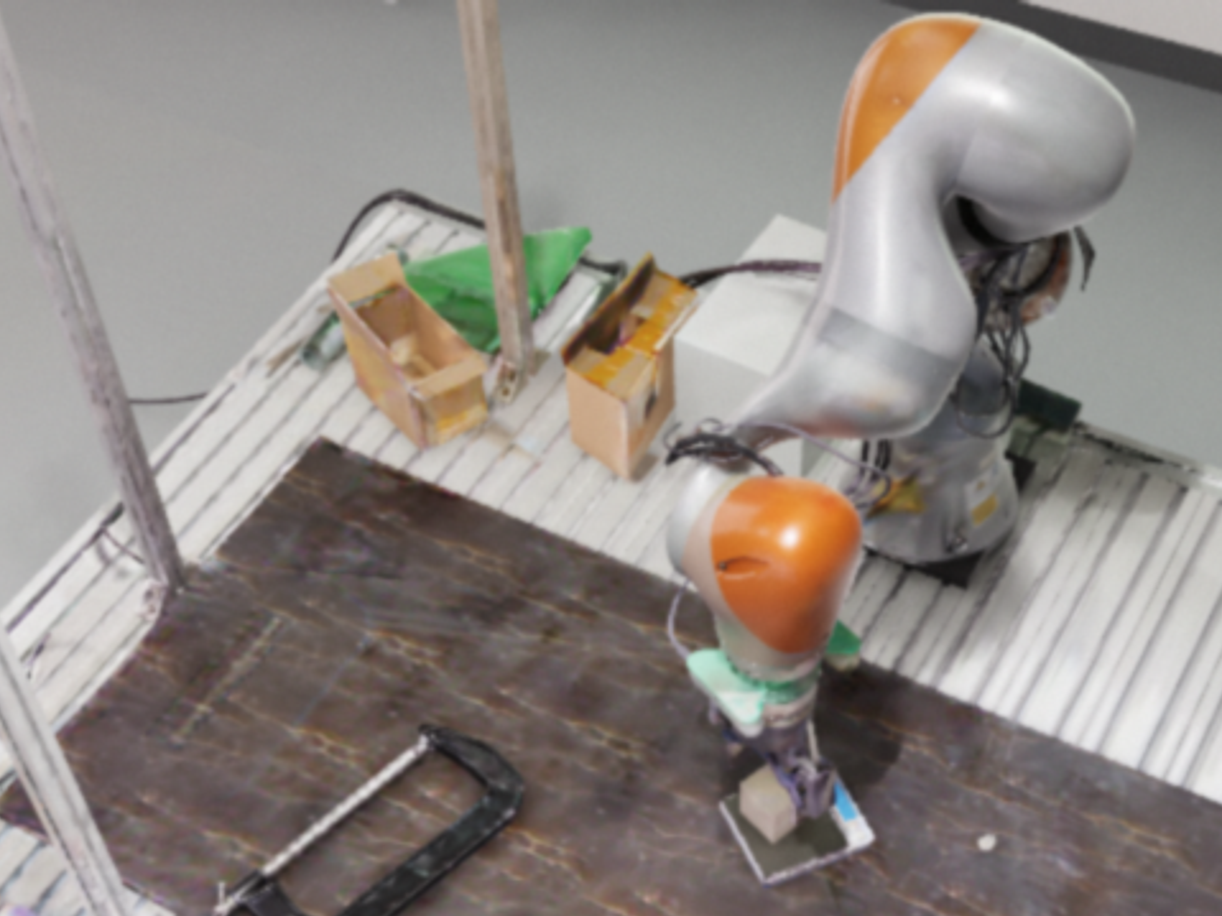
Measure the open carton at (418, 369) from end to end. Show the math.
Actual size: about 24.9 cm
Edges: (336, 273), (469, 430)
Size in pixels = sqrt((469 - 336)^2 + (430 - 273)^2) = 206 px
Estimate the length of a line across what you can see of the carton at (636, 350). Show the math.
Actual size: about 22.7 cm
Edges: (575, 443), (681, 283)
Size in pixels = sqrt((681 - 575)^2 + (443 - 283)^2) = 192 px
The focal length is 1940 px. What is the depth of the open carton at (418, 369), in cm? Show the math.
Depth = focal length * actual size / size in pixels = 1940 * 24.9 / 206 = 234.5 cm
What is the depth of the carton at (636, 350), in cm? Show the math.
Depth = focal length * actual size / size in pixels = 1940 * 22.7 / 192 = 229.4 cm
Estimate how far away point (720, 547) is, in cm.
158.5
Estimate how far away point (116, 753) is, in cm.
206.2
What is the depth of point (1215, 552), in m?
2.144
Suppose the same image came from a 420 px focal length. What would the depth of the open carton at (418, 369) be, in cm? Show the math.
Depth = focal length * actual size / size in pixels = 420 * 24.9 / 206 = 50.8 cm
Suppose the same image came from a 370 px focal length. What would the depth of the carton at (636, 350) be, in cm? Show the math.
Depth = focal length * actual size / size in pixels = 370 * 22.7 / 192 = 43.7 cm
